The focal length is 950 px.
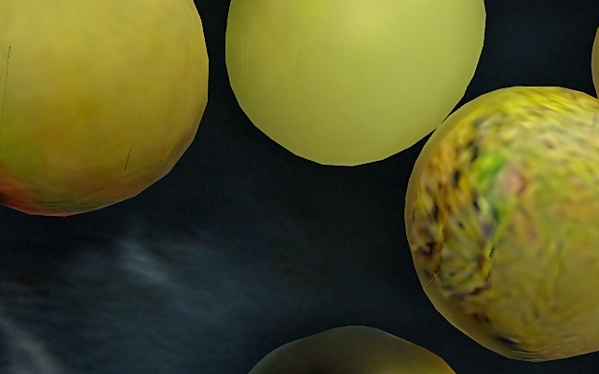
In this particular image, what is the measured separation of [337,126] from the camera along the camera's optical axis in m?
0.11

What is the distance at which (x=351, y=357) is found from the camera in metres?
0.10

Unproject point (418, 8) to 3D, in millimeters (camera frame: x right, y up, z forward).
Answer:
(13, 19, 103)

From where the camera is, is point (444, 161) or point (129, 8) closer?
point (129, 8)

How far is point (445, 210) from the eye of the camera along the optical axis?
0.357 feet

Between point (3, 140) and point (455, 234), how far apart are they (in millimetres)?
51

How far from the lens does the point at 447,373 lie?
10.6 cm

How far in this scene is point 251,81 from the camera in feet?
0.35

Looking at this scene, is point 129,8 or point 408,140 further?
point 408,140

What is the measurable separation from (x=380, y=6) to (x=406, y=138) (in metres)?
0.02

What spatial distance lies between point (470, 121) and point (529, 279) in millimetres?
20

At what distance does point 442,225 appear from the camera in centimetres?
10.9

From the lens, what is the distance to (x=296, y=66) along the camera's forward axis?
10.3 centimetres

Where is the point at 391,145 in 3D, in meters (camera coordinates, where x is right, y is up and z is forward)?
(0.011, 0.005, 0.110)

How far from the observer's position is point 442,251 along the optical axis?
0.11 m

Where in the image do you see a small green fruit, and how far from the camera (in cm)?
(380, 22), 10.1 cm
